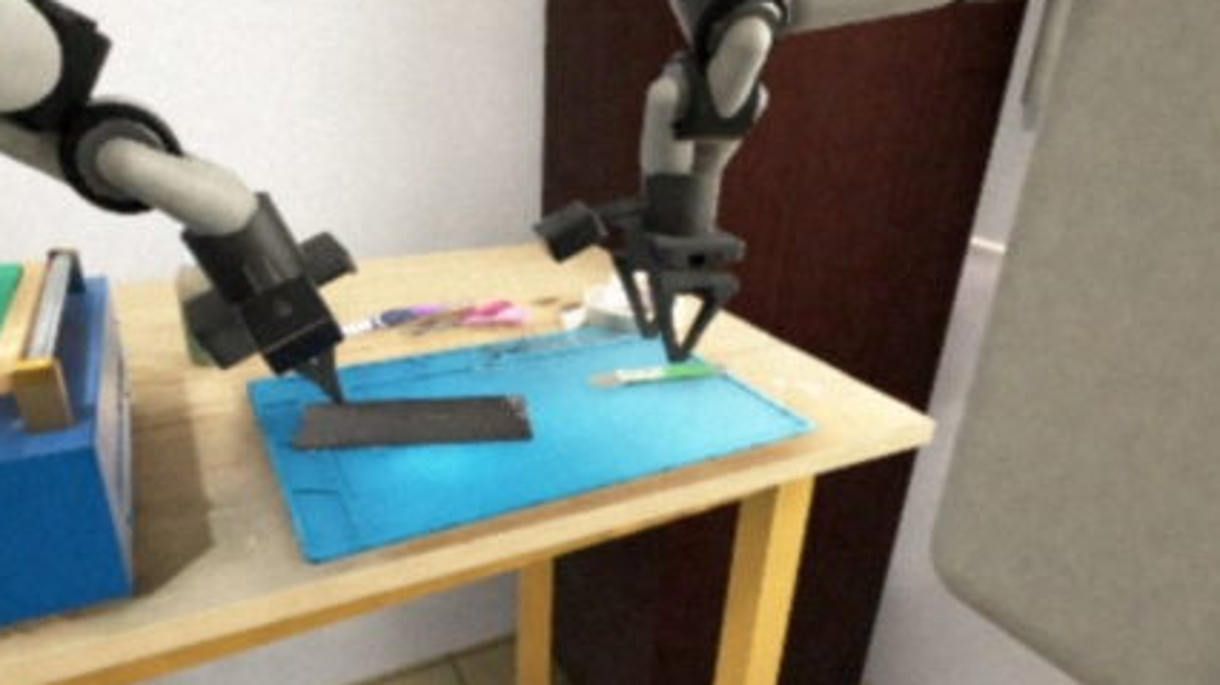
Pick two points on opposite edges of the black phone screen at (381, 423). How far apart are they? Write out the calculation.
Real size ≈ 16.1 cm
Edge pixels: (298, 427), (529, 417)
Apparent size = √((529 - 298)² + (427 - 417)²) = 231 px
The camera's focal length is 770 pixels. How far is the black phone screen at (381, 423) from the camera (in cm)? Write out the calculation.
Distance = focal length × real size / apparent size = 770 × 16.1 / 231 = 53.7 cm
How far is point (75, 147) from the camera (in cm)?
39.0
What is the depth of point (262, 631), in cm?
45.9
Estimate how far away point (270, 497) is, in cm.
46.4
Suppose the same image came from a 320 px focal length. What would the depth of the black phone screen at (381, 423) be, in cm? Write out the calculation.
Distance = focal length × real size / apparent size = 320 × 16.1 / 231 = 22.3 cm
